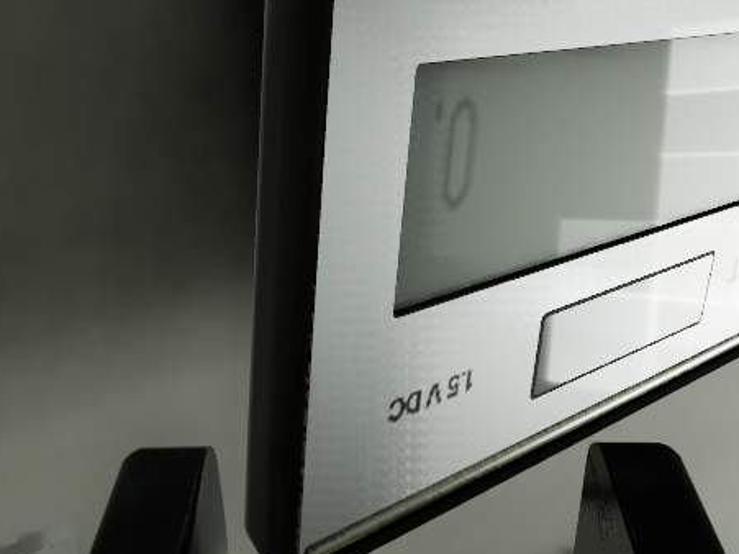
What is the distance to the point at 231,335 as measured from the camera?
0.381 feet

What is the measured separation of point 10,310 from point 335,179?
3.5cm

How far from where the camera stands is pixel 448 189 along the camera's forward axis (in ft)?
0.298

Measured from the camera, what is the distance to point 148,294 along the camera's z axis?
0.103 meters

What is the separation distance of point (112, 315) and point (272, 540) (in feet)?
0.092

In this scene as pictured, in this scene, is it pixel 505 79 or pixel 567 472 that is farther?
pixel 567 472

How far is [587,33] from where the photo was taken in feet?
0.314

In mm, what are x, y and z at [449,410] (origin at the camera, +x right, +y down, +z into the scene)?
(8, 13, 100)

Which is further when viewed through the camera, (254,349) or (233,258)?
(233,258)

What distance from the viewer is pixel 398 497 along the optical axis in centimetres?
9.9

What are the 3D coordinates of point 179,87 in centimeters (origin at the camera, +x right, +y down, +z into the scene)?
(-1.7, -1.7, 8.9)

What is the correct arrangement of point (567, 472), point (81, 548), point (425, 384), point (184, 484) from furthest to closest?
1. point (567, 472)
2. point (81, 548)
3. point (425, 384)
4. point (184, 484)

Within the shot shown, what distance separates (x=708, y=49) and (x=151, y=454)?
0.255 feet

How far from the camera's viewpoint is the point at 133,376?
10.9 cm

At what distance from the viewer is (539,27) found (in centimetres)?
9.0

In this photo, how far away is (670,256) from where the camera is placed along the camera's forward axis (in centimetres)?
12.2

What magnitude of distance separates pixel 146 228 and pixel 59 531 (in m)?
0.042

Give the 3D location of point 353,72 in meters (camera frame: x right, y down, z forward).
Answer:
(-0.001, -0.016, 0.077)

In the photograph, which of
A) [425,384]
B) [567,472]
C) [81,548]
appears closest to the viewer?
[425,384]

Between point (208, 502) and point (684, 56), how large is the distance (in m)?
0.072

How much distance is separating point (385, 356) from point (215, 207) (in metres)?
0.025

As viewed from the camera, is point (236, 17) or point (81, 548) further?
point (81, 548)

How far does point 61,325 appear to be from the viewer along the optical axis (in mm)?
97
